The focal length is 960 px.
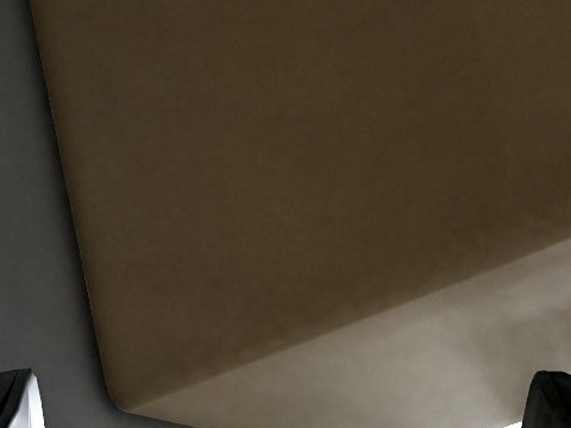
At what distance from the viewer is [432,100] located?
0.465 feet

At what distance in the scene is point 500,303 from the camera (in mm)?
152

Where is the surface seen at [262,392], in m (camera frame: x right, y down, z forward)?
(-0.004, 0.030, 0.162)

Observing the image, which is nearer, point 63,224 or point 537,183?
point 537,183

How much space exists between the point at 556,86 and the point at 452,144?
16mm

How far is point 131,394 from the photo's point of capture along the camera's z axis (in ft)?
0.484

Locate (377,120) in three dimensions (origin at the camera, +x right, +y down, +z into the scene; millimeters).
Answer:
(14, -14, 144)

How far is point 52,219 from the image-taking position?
6.14 inches

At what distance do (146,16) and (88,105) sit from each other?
0.019 m

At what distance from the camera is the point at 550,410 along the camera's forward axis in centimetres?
8.2

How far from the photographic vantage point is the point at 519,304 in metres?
0.156

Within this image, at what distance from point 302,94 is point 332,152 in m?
0.012

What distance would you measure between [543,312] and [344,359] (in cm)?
3.5

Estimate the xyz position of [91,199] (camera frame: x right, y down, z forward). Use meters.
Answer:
(-0.033, -0.002, 0.160)

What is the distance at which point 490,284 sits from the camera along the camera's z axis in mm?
142

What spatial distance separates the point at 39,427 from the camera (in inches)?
3.58

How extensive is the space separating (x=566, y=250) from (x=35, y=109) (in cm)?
9.1

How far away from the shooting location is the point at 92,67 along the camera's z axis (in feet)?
0.551
